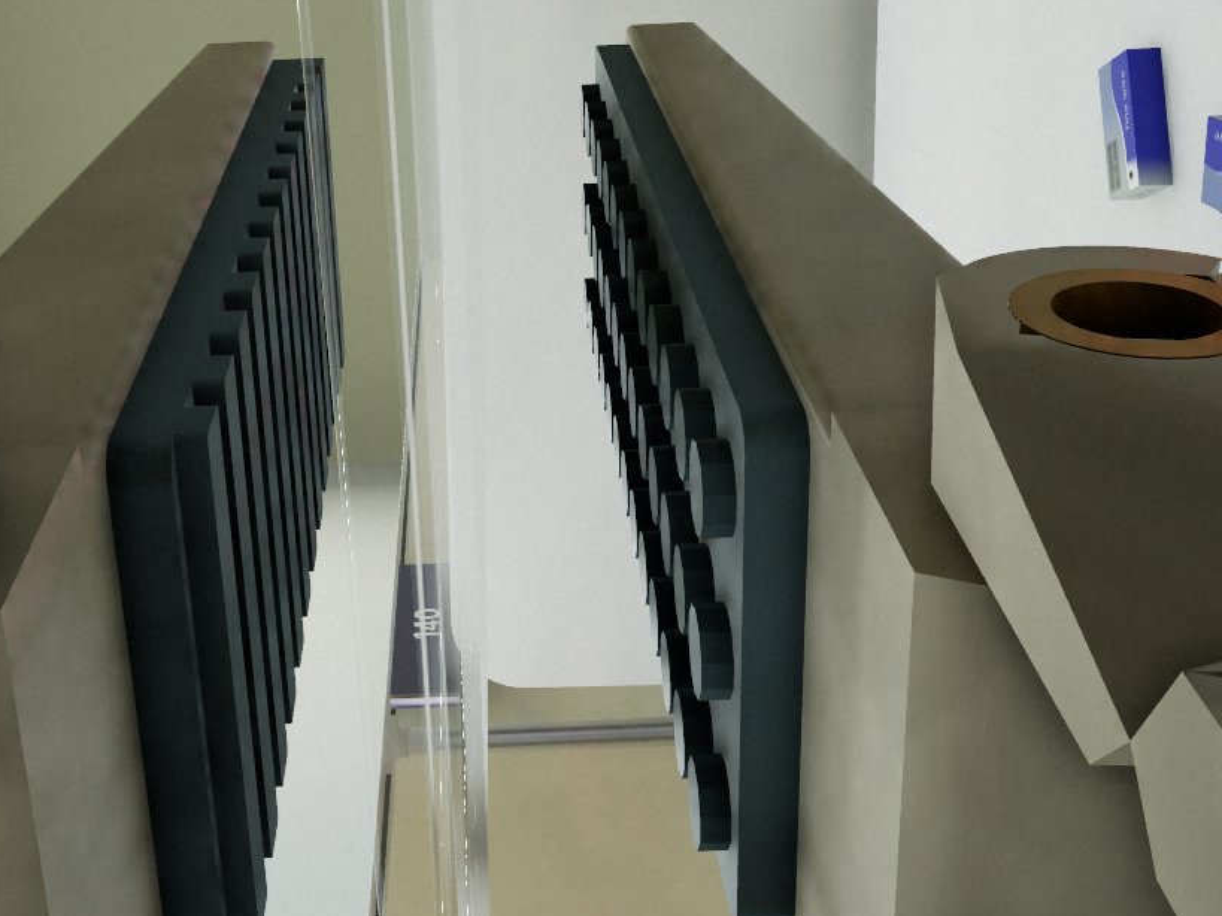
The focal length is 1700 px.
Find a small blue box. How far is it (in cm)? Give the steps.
Location: (1136, 114)
Edge pixels: (1128, 49), (1142, 199)
Size in pixels = √((1142 - 1128)² + (199 - 49)²) = 151 px
True size ≈ 5.6 cm
Depth = focal length · true size / size in pixels = 1700 · 5.6 / 151 = 63.0 cm
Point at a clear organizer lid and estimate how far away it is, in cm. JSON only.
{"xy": [399, 393], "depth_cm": 9.0}
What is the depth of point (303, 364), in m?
0.082
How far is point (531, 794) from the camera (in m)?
1.104
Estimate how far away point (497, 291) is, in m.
1.077
